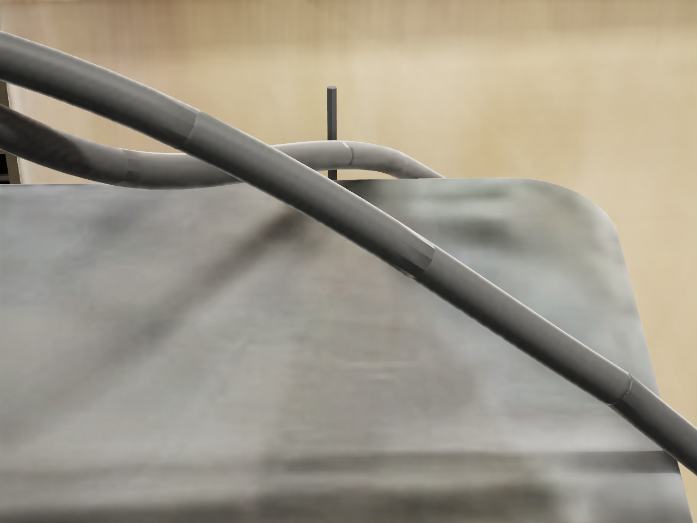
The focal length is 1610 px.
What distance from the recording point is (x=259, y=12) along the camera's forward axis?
580 millimetres

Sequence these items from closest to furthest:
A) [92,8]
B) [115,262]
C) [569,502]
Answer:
1. [569,502]
2. [115,262]
3. [92,8]

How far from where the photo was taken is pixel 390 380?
0.255m

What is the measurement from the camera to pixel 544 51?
601mm

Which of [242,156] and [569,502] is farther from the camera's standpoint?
[569,502]

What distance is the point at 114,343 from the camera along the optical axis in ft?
0.858

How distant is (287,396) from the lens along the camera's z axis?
252mm

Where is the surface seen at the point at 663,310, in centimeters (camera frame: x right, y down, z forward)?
(13.4, 2.1, 68.6)

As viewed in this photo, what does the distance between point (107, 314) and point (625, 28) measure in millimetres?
372

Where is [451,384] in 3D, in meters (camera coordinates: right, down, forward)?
(0.016, 0.019, 0.254)

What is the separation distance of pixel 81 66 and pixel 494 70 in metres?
0.426

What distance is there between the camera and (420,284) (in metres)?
0.216

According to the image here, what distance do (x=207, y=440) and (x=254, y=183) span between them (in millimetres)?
57

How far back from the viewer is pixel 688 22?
59.9 cm

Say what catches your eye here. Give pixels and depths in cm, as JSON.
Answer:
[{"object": "loose cord", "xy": [172, 175], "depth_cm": 22.0}]

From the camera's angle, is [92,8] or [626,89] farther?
[626,89]

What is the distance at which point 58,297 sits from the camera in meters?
0.271

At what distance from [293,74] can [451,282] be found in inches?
15.38
